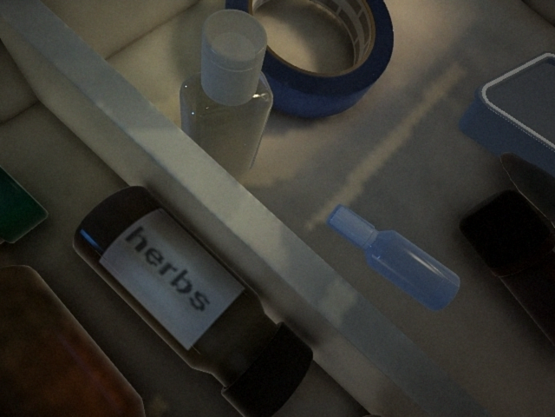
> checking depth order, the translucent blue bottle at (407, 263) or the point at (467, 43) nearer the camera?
The translucent blue bottle at (407, 263)
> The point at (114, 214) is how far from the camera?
Approximately 0.16 meters
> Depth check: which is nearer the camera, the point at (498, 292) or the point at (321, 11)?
The point at (498, 292)
